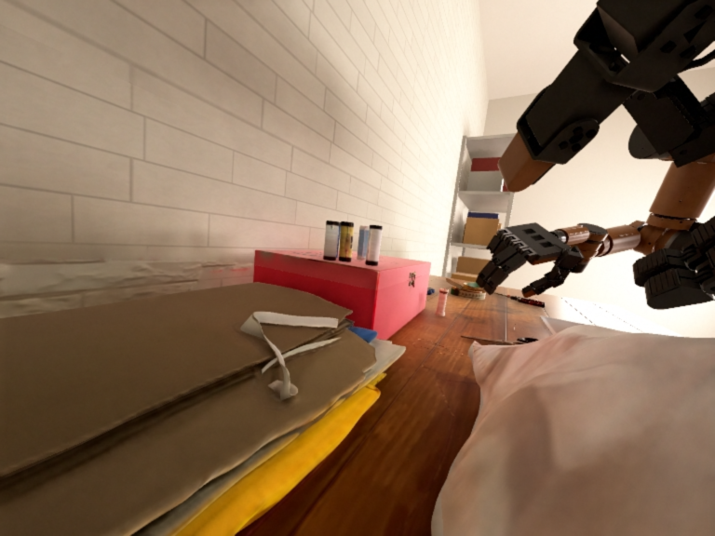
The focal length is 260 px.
Prompt: How far off is the spot at pixel (306, 208) from whoever took this picture (m)? Roughly is fine.
Response: 0.63

Prompt: How far off is the coiled measuring tape at (476, 294) from whoever took this picture (m)? Roughly is fine.
Response: 0.76

Prompt: How far off is the white strip at (287, 392) from whoever took this picture (m)? Roughly is fine.
Response: 0.14

Prompt: How far off is the yellow thread spool at (348, 245) from whoever took this picture (m)? Roughly is fine.
Response: 0.37

Prompt: How far off is the spot at pixel (619, 454) from whoever took this picture (m)? Roughly is fine.
Response: 0.09

